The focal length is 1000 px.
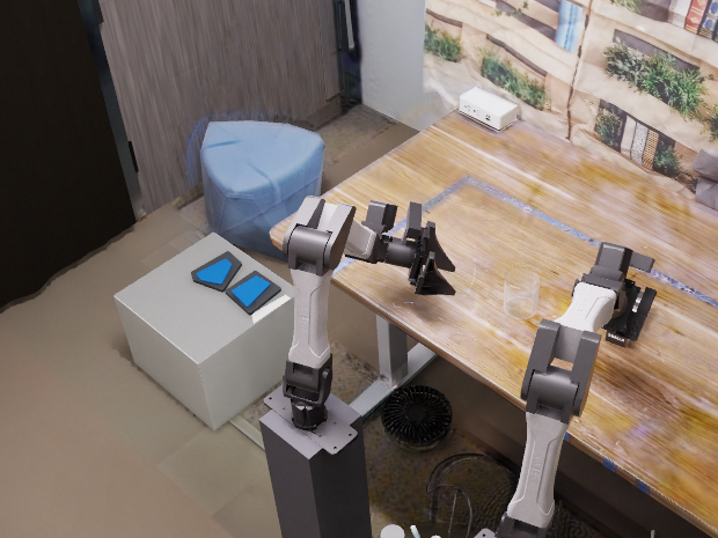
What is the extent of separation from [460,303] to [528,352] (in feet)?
0.633

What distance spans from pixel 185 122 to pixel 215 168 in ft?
1.550

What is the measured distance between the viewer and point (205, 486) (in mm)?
2859

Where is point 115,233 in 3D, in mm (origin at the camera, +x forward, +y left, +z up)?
(3632, 886, 130)

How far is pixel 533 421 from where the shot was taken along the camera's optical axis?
1486mm

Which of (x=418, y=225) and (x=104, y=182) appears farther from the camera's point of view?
(x=104, y=182)

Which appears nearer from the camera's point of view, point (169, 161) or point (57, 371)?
point (57, 371)

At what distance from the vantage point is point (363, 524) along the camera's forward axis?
214.2cm

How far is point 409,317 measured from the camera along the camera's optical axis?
2.097 meters

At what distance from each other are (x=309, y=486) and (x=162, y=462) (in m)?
1.133

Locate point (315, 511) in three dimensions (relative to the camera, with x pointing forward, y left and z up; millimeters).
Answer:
(1967, 86, -479)

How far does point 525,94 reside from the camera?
252.0 cm

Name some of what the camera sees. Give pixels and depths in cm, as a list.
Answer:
- white box (486,102): 258.5 cm
- clear beaker (520,284): 209.7 cm
- black slatted disc (410,432): 289.2 cm

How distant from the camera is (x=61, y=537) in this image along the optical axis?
2.762 m

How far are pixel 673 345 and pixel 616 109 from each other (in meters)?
0.621

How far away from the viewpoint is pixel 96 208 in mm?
3513

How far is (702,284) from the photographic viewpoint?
6.958 feet
